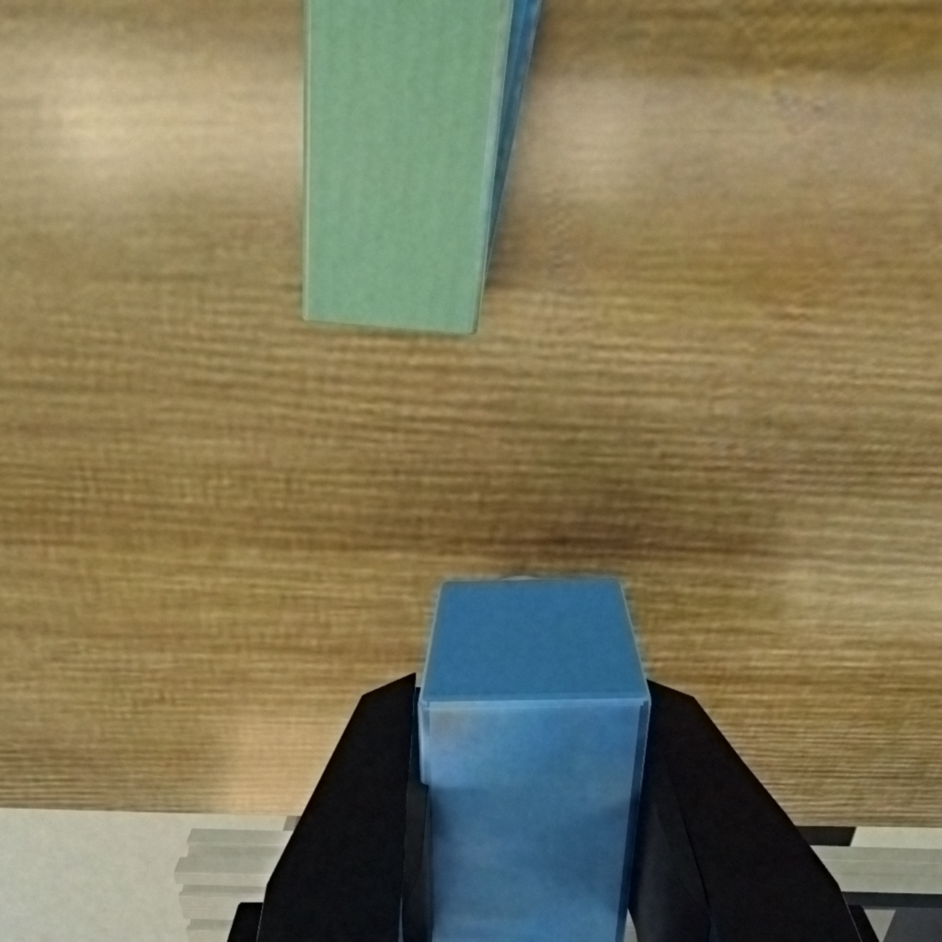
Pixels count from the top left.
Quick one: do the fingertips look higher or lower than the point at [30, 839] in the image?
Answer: The fingertips are higher in the image.
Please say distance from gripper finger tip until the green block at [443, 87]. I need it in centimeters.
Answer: The green block at [443, 87] is 10.4 cm away.
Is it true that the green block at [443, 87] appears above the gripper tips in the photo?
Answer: Yes.
